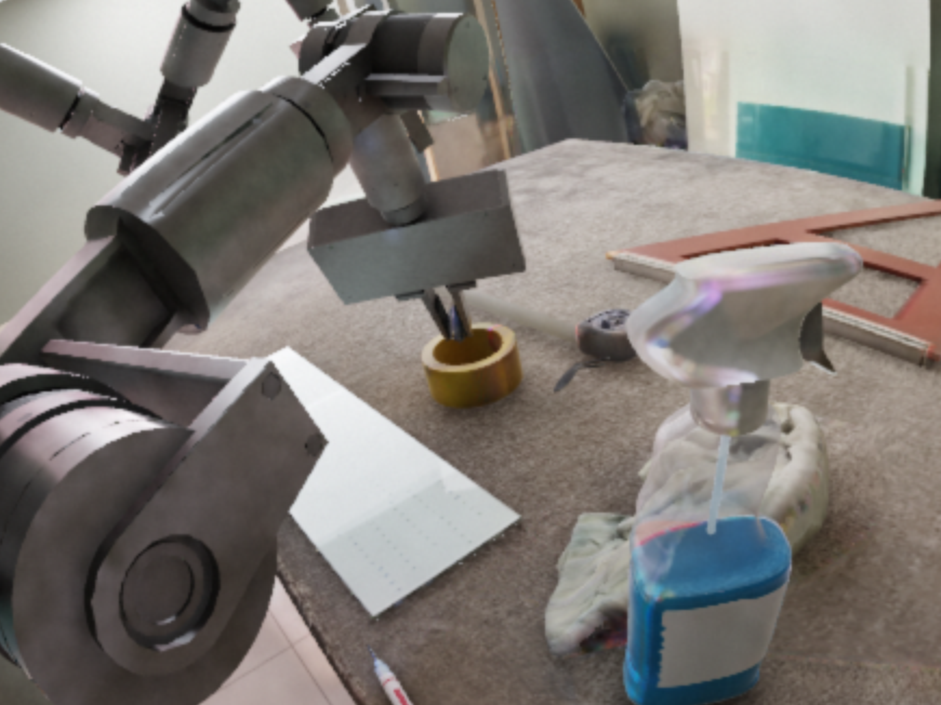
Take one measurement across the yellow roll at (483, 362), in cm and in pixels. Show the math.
True span ≈ 9.8 cm
Edge pixels: (428, 380), (519, 352)
Span in the image = sqrt((519 - 428)^2 + (380 - 352)^2) = 95 px
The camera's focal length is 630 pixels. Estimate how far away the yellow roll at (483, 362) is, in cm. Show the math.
Distance from the camera = focal length * true span / span in the image = 630 * 9.8 / 95 = 65.0 cm
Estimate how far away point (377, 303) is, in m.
0.935
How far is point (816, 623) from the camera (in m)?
0.338
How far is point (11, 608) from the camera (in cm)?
8.8
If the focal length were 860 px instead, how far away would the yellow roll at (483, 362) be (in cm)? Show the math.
Distance from the camera = focal length * true span / span in the image = 860 * 9.8 / 95 = 88.7 cm
